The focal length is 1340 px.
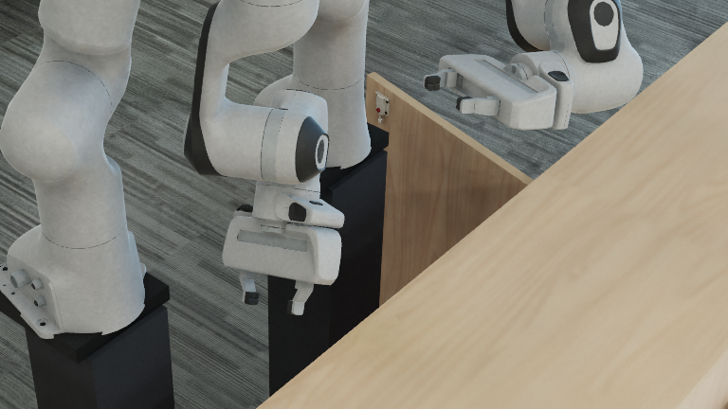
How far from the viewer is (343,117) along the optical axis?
2.074 metres

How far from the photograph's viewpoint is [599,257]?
199.2 cm

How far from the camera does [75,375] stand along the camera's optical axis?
6.033ft

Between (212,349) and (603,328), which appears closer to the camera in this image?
(603,328)

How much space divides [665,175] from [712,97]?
26.7cm

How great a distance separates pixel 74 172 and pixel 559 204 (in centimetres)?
81.6

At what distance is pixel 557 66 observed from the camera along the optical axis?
1745 mm

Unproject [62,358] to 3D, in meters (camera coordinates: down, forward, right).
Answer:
(0.211, 1.840, -0.414)

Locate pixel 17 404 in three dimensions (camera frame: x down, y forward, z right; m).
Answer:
(0.437, 2.926, -0.755)

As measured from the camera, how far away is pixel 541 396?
1.762m

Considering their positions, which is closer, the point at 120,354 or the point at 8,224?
the point at 120,354

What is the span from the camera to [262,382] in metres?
3.005

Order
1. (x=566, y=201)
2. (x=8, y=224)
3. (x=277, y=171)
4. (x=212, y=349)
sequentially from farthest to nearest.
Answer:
(x=8, y=224) → (x=212, y=349) → (x=566, y=201) → (x=277, y=171)

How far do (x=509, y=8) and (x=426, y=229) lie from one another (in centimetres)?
66.5

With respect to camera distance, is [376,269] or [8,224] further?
[8,224]

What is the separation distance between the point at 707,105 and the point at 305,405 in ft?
3.262

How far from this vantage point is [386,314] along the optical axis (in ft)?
6.157

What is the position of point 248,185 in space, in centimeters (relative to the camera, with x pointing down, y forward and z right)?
(-5.2, 358.1, -30.7)

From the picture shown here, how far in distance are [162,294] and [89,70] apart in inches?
15.22

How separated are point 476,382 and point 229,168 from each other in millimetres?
431

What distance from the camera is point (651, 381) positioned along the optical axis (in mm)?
1790

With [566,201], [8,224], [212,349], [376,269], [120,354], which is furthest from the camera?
[8,224]

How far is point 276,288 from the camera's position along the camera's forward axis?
2327 millimetres
